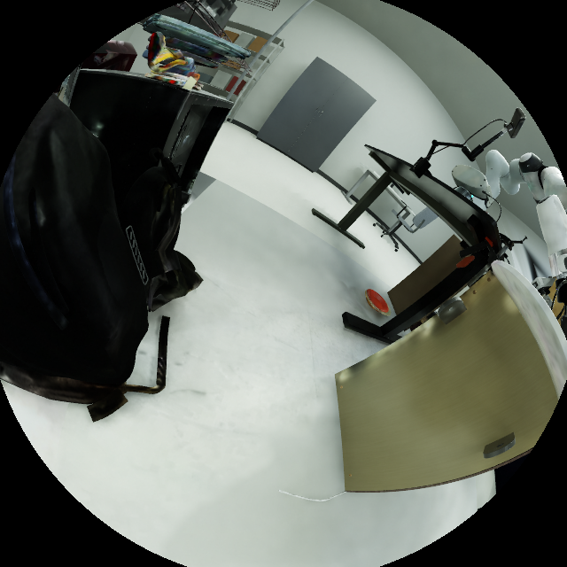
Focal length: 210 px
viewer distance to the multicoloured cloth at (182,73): 200 millimetres.
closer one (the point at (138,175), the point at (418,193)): The point at (138,175).
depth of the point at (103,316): 120 millimetres.
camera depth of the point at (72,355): 124 millimetres.
